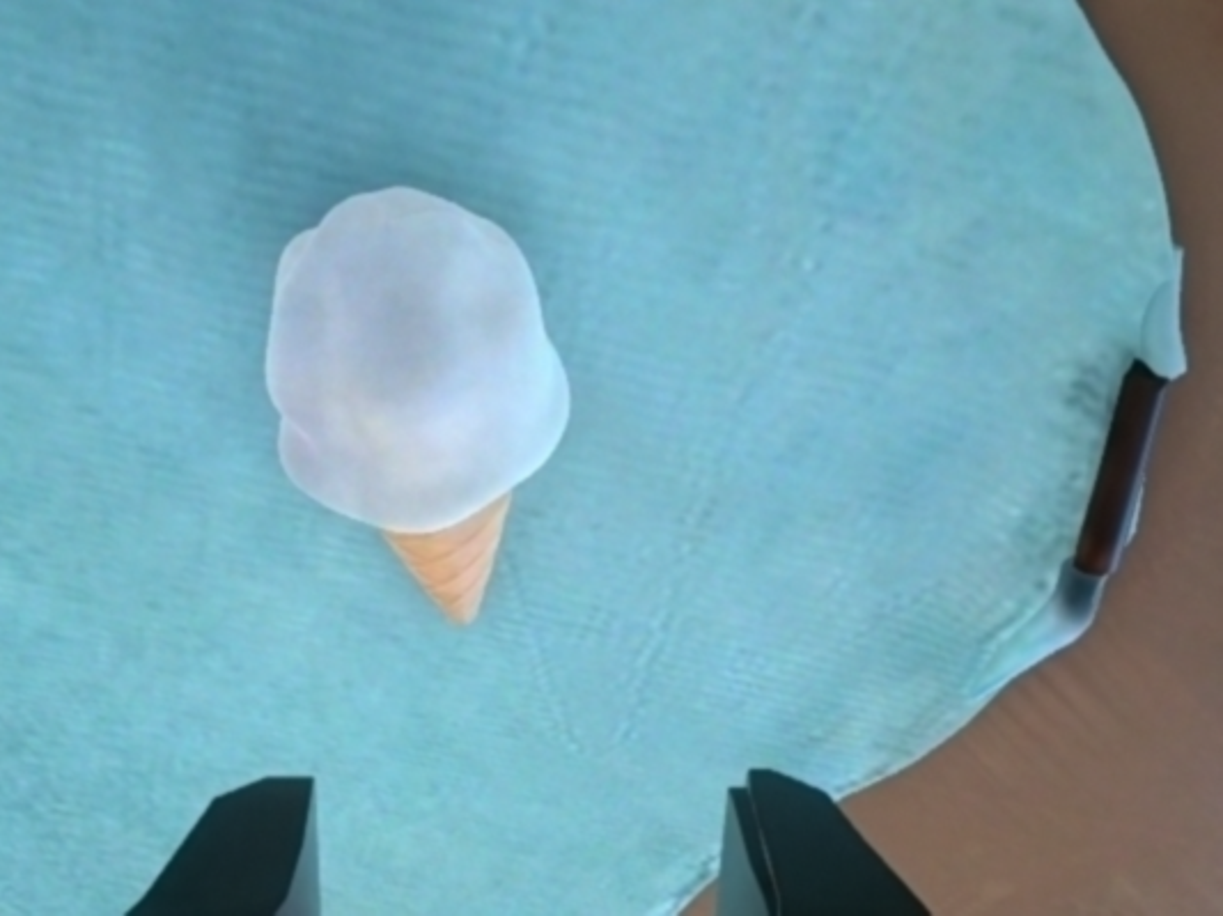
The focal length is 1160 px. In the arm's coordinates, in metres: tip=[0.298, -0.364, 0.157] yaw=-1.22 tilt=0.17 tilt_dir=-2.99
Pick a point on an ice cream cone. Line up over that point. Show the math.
Ice cream cone: at (423, 299)
Where the gripper would land: (522, 517)
Gap right in the image ≈ -0.013 m
Gap up in the image ≈ 0.063 m
Image right, in the arm's axes = (cos(yaw), sin(yaw)) = (cos(-1.22), sin(-1.22)) = (0.344, -0.939)
Image up, in the arm's axes = (-sin(yaw), cos(yaw)) = (0.939, 0.344)
Move = gap right × image right + gap up × image up = -0.013 × (0.344, -0.939) + 0.063 × (0.939, 0.344) = (0.055, 0.034) m
Target = tip + move = (0.298, -0.364) + (0.055, 0.034) = (0.353, -0.330) m
Length of the move = √(0.055² + 0.034²) = 0.065 m
Lined up already (within 0.02 m)? 0.065 ≥ 0.02, so no
